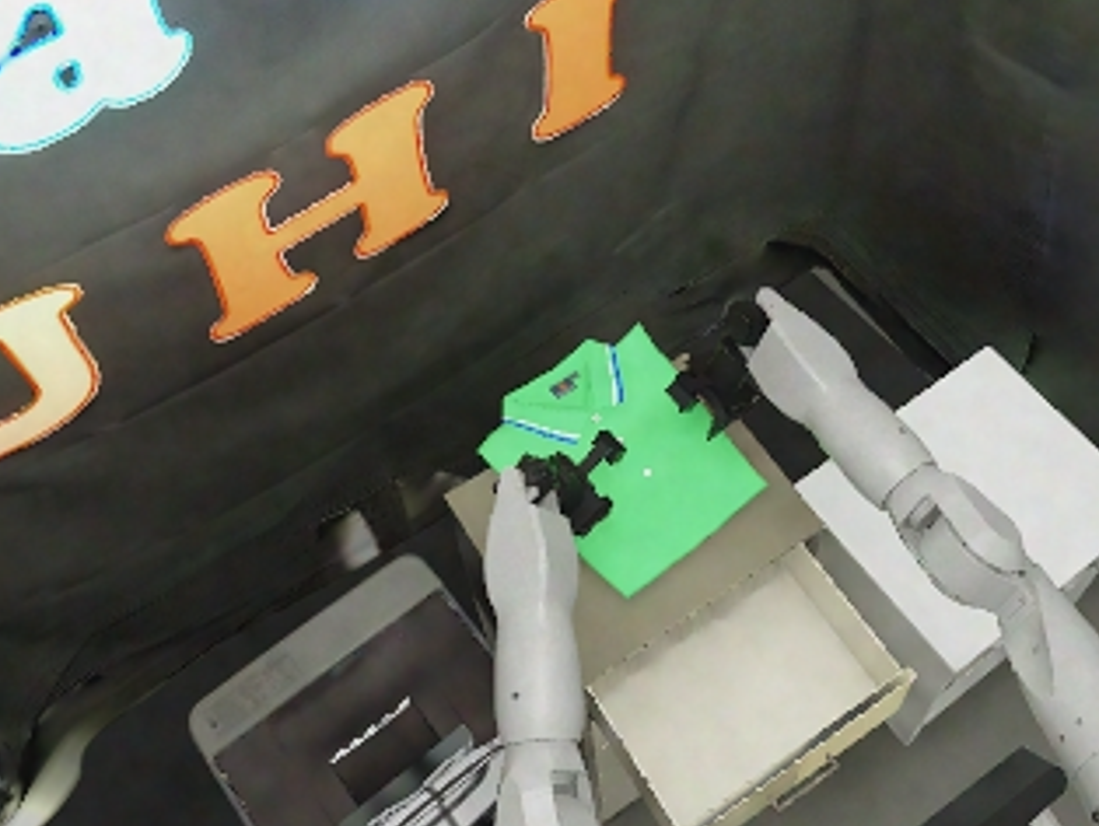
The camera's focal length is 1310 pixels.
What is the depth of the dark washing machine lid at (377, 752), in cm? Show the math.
Physical span: about 25.9 cm
Opposite edges: (322, 678), (424, 815)
Span in pixels = sqrt((424 - 322)^2 + (815 - 678)^2) = 171 px
Distance = focal length * physical span / span in pixels = 1310 * 25.9 / 171 = 198.4 cm
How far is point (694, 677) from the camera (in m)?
1.973
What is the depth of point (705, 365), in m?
1.905
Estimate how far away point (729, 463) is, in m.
1.968
